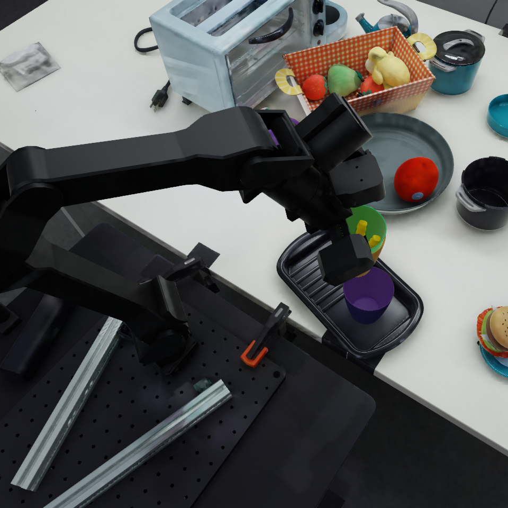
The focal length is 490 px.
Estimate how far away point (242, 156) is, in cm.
44.9
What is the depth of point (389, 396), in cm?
153.1
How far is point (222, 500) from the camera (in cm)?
67.2
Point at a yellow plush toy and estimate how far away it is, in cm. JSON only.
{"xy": [393, 76], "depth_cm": 101.1}
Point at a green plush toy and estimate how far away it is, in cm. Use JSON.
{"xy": [344, 82], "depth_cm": 105.5}
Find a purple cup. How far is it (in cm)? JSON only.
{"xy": [363, 296], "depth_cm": 83.5}
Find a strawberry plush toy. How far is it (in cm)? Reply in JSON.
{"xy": [311, 88], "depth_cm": 105.2}
